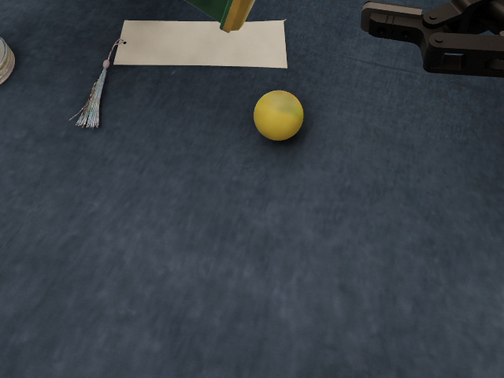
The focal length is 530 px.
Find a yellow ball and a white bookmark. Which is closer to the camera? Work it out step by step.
Yellow ball: at (282, 116), depth ≈ 50.7 cm
White bookmark: at (202, 37), depth ≈ 62.0 cm
Compare the depths: 50.7 < 62.0
Closer to the camera: yellow ball
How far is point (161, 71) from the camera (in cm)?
60.5
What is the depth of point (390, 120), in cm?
54.6
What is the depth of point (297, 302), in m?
0.47
